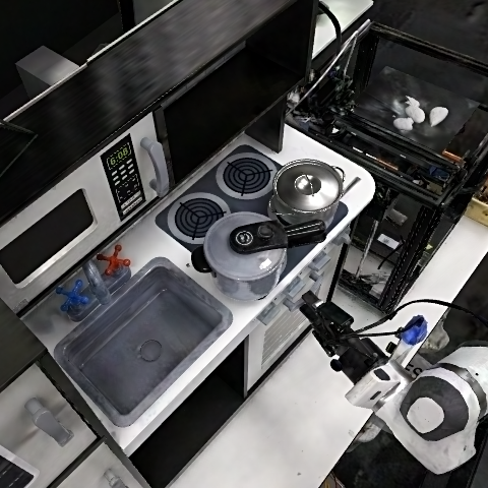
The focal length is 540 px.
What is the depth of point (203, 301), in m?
0.908
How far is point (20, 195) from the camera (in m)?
0.588
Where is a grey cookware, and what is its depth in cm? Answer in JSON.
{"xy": [229, 254], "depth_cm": 83.6}
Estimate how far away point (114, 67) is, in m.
0.688
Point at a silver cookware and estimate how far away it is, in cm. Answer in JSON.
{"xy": [305, 195], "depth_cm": 92.9}
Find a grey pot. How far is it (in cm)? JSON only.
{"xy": [250, 288], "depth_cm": 84.6}
